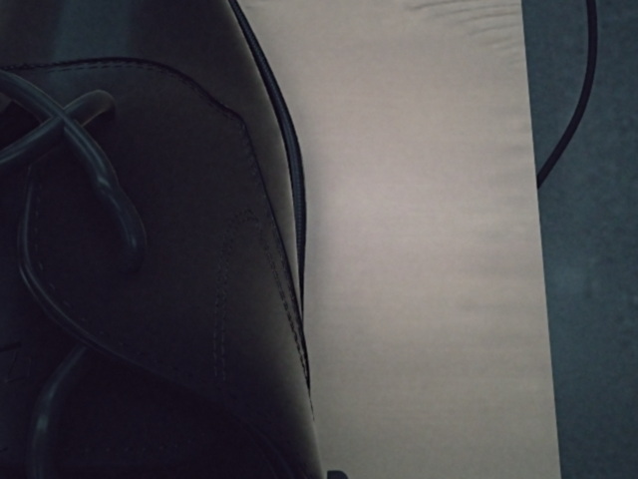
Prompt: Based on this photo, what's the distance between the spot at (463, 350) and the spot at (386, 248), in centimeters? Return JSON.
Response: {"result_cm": 4.6}

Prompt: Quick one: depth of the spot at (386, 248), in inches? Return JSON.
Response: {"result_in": 8.3}

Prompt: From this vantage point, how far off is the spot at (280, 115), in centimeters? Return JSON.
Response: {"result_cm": 18.1}

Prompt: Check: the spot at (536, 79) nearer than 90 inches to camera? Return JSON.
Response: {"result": true}

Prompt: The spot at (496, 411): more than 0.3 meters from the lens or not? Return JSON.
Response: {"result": false}

